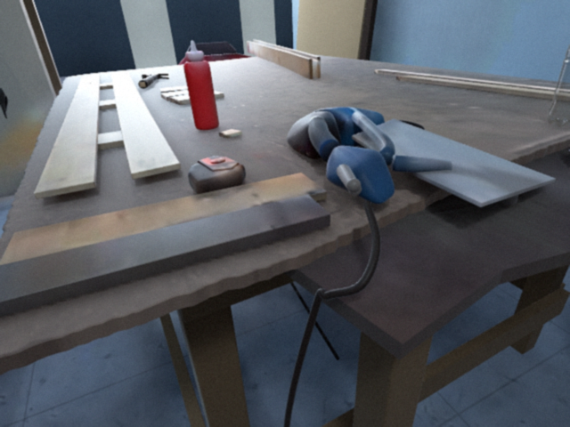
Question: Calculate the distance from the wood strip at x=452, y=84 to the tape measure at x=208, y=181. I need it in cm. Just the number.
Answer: 92.9

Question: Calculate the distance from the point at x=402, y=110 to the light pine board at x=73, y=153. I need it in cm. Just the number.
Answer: 74.5

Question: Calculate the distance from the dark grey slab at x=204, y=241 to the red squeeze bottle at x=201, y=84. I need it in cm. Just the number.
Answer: 50.9

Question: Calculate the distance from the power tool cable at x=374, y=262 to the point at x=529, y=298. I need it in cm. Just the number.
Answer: 112.6

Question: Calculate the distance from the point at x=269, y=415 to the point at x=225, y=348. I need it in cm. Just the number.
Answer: 69.2

